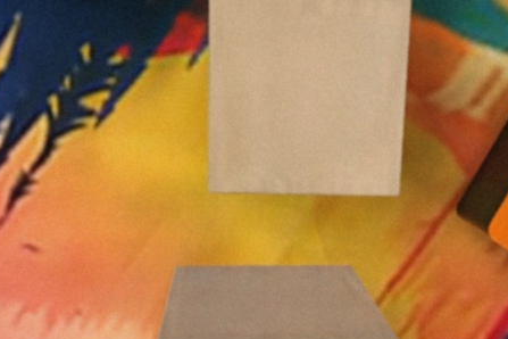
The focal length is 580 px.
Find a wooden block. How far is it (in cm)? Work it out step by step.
Pixel: (291, 71)
Endpoints: (207, 93), (405, 96)
Apparent size = √((405 - 207)² + (96 - 93)²) = 198 px
Actual size ≈ 5.8 cm
Depth = focal length · actual size / apparent size = 580 · 5.8 / 198 = 17.0 cm
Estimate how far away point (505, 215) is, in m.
0.197
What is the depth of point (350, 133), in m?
0.173
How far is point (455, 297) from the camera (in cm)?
24.2
